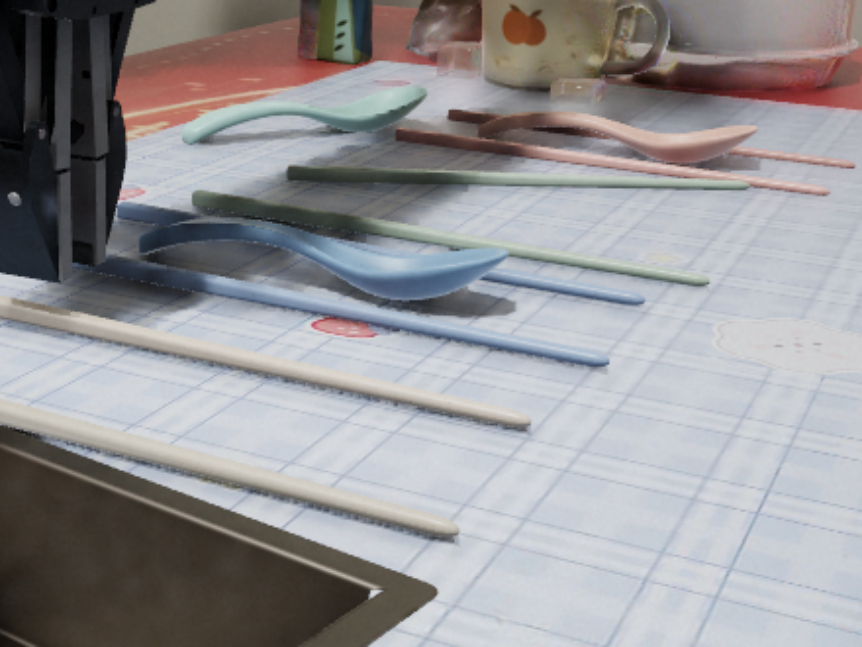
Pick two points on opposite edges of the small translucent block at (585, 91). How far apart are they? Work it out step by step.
Real size ≈ 3.8 cm
Opposite edges: (550, 91), (607, 91)
Size in the image = 607 - 550 = 57 px
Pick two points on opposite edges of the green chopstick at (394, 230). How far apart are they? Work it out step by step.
Real size ≈ 22.9 cm
Opposite edges: (192, 197), (708, 283)
Size in the image = √((708 - 192)² + (283 - 197)²) = 523 px
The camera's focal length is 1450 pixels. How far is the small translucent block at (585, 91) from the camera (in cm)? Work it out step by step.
Distance from the camera = focal length × real size / size in the image = 1450 × 3.8 / 57 = 96.7 cm
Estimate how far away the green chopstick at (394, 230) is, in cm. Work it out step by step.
Distance from the camera = focal length × real size / size in the image = 1450 × 22.9 / 523 = 63.5 cm
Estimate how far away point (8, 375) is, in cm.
46.0
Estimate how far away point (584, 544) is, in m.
0.362
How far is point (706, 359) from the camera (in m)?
0.492
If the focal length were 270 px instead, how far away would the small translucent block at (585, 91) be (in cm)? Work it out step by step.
Distance from the camera = focal length × real size / size in the image = 270 × 3.8 / 57 = 18.0 cm
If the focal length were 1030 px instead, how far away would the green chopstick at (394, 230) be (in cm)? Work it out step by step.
Distance from the camera = focal length × real size / size in the image = 1030 × 22.9 / 523 = 45.1 cm
